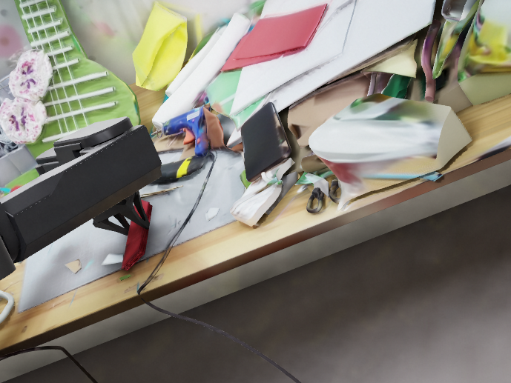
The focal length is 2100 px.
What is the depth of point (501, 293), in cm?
402.2
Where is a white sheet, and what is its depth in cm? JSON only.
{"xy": [337, 32], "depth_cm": 342.6}
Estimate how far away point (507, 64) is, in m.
3.180
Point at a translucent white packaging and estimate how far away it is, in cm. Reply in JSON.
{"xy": [408, 149], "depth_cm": 317.4}
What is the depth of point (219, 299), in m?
4.499
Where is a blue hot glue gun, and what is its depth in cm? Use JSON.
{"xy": [196, 132], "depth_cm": 357.9}
